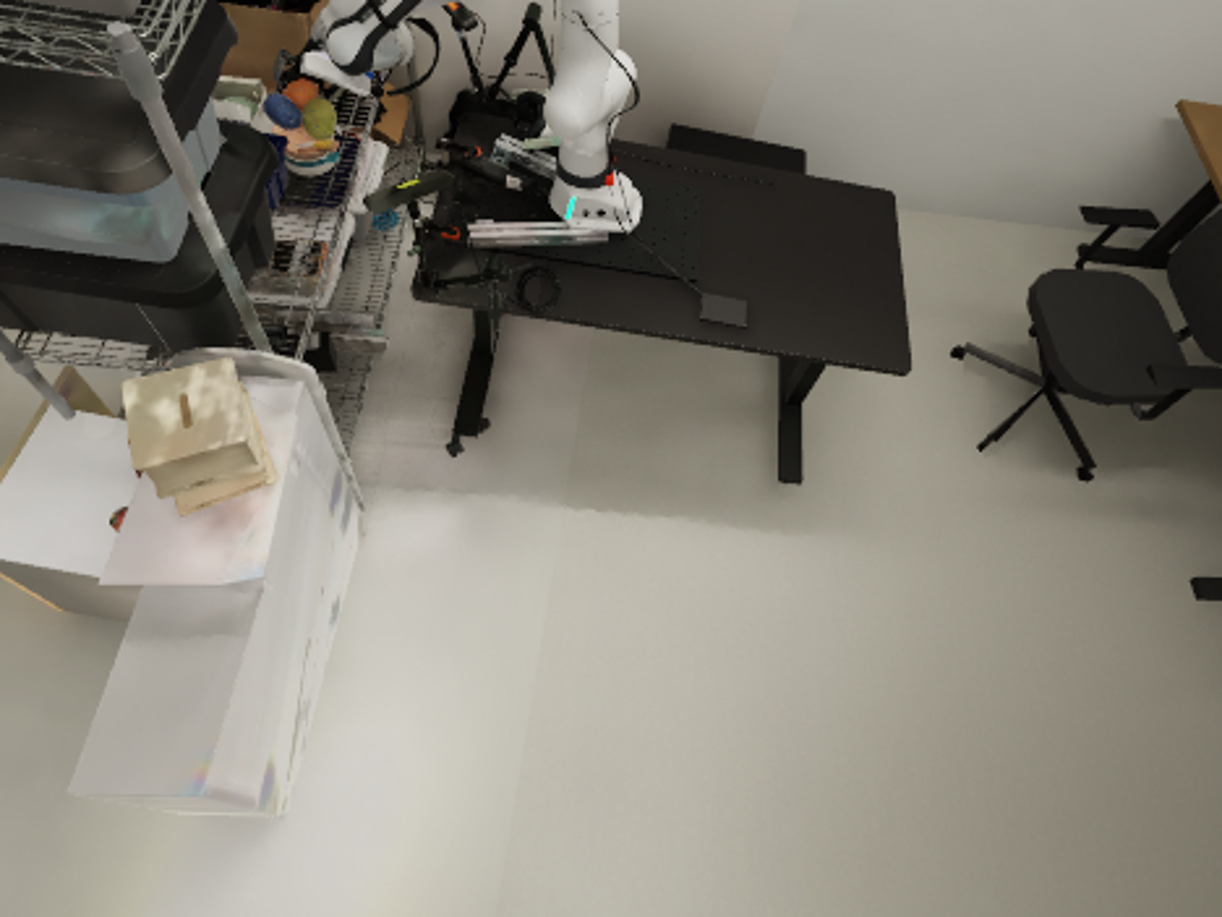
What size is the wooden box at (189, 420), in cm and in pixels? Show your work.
True size ≈ 20.1 cm
Opposite edges: (177, 368), (204, 485)
Apparent size = √((204 − 177)² + (485 − 368)²) = 120 px
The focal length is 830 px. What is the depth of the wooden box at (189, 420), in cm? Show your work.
Depth = focal length × true size ÷ apparent size = 830 × 20.1 ÷ 120 = 139.0 cm
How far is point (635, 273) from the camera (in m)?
2.020
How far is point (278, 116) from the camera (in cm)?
171.9
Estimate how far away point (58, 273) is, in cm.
145.6
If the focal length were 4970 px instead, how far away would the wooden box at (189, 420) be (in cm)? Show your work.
Depth = focal length × true size ÷ apparent size = 4970 × 20.1 ÷ 120 = 832.5 cm
